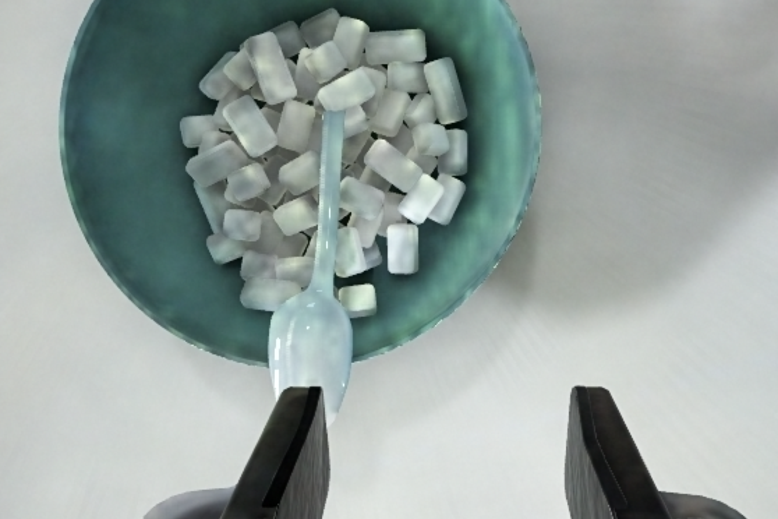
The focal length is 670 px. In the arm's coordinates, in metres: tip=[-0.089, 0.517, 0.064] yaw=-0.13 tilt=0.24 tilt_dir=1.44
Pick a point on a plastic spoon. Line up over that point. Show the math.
Plastic spoon: pixel (326, 334)
Going straight down, the gripper lands at: (443, 318)
Error right in the picture ≈ -0.041 m
Error up in the picture ≈ -0.005 m
Picture right, in the arm's axes = (cos(yaw), sin(yaw)) = (cos(-0.13), sin(-0.13)) = (0.992, -0.130)
Picture up, in the arm's axes = (-sin(yaw), cos(yaw)) = (0.130, 0.992)
Move = error right × picture right + error up × picture up = -0.041 × (0.992, -0.130) + (-0.005) × (0.130, 0.992) = (-0.041, 0.000) m
New position = tip + move = (-0.089, 0.517) + (-0.041, 0.000) = (-0.130, 0.517) m
Distance to move = √((-0.041)² + 0.000²) = 0.041 m
Lined up before the move (within 0.02 m)? 0.041 ≥ 0.02, so no
